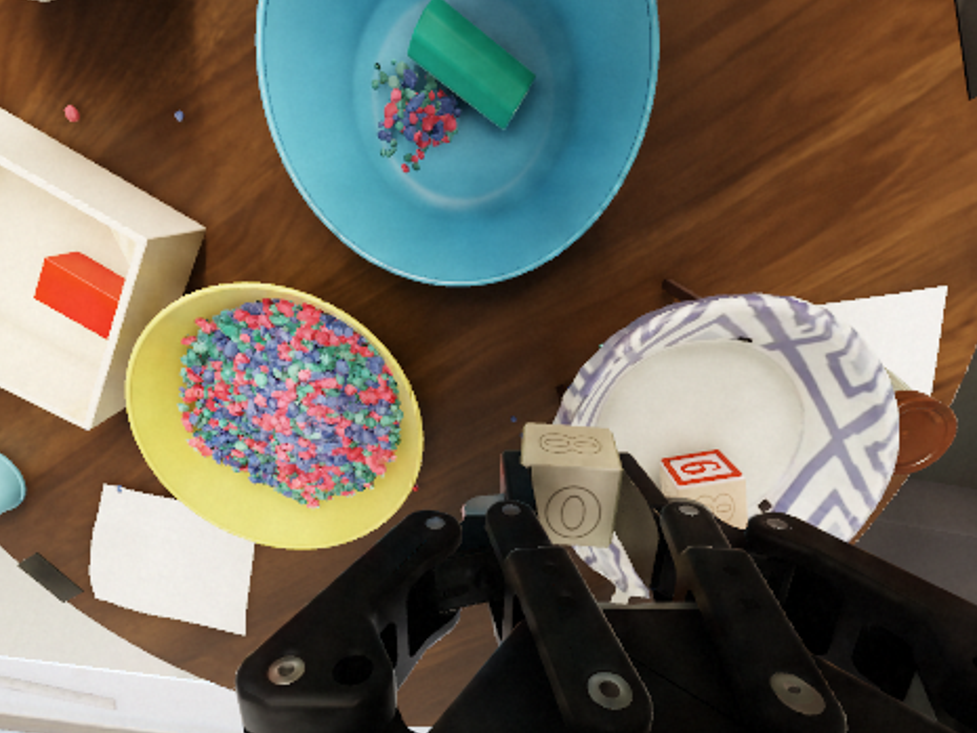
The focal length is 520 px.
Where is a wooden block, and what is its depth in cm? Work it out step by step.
Pixel: (576, 494)
Edge pixels: (566, 543), (573, 426)
Span in the image = √((573 − 566)² + (543 − 426)²) = 117 px
Actual span ≈ 3.8 cm
Distance = focal length × actual span ÷ span in the image = 520 × 3.8 ÷ 117 = 16.9 cm
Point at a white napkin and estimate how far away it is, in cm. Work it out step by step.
Pixel: (156, 570)
Edge pixels: (92, 541), (249, 576)
Span in the image = √((249 − 92)² + (576 − 541)²) = 161 px
Actual span ≈ 12.8 cm
Distance = focal length × actual span ÷ span in the image = 520 × 12.8 ÷ 161 = 41.3 cm
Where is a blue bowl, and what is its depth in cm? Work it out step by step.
Pixel: (333, 13)
Edge pixels: (256, 40), (659, 40)
Span in the image = 659 − 256 = 403 px
Actual span ≈ 17.6 cm
Distance = focal length × actual span ÷ span in the image = 520 × 17.6 ÷ 403 = 22.7 cm
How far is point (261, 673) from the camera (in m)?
0.078
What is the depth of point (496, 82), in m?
0.258
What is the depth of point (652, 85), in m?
0.226
